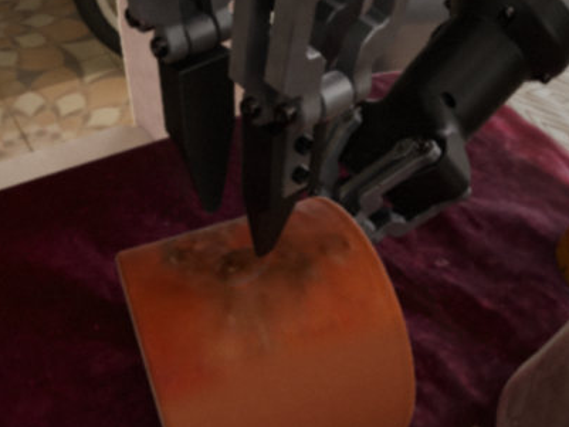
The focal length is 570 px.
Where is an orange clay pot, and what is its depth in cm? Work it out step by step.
Location: (300, 382)
Edge pixels: (149, 382), (401, 309)
Size in pixels = √((401 - 149)² + (382 - 309)²) = 262 px
Real size ≈ 9.6 cm
Distance = focal length · real size / size in pixels = 570 · 9.6 / 262 = 20.9 cm
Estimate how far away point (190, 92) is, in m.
0.173
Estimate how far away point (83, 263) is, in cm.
36.8
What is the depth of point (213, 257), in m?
0.223
